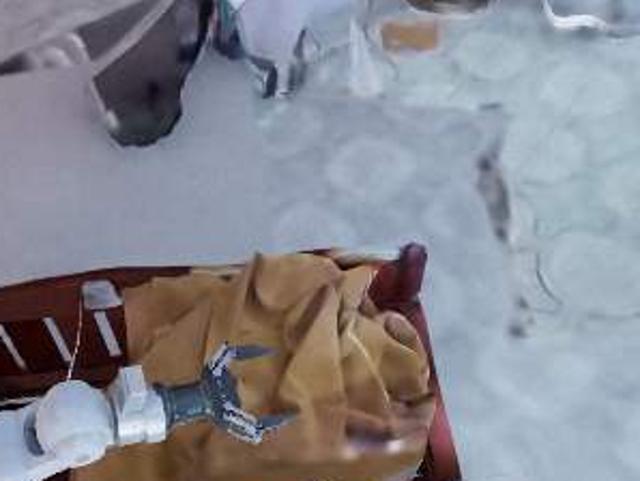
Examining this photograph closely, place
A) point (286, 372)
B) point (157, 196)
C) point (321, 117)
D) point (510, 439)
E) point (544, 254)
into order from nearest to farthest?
point (286, 372)
point (510, 439)
point (544, 254)
point (157, 196)
point (321, 117)

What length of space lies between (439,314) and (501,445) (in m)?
0.414

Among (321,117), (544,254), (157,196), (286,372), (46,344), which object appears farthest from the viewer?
(321,117)

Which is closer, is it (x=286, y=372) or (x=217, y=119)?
(x=286, y=372)

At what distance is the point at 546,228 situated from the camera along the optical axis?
222.2cm

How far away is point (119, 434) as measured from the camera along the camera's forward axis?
30.83 inches

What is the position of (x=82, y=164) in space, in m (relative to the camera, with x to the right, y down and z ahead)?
(-0.897, -0.291, 2.425)

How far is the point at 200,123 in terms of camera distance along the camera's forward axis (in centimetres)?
254.4

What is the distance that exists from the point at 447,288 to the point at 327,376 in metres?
0.894

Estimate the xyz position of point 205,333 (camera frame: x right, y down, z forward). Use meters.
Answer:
(-0.233, 0.190, 1.321)

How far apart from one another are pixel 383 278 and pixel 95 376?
2.377 ft

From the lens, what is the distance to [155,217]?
226.4cm

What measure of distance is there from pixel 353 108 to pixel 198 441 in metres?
1.653

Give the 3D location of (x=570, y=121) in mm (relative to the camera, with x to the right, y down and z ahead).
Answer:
(871, -418, 2509)

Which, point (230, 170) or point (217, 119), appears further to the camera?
point (217, 119)

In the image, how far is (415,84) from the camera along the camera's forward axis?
2.645 metres

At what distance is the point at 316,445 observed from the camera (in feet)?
4.042

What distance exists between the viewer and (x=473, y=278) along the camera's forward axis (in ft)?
6.921

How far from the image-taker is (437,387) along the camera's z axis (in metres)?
1.353

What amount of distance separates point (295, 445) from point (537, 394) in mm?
905

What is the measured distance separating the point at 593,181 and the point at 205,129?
4.474 ft

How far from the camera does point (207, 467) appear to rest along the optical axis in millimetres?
1199

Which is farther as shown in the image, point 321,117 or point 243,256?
point 321,117
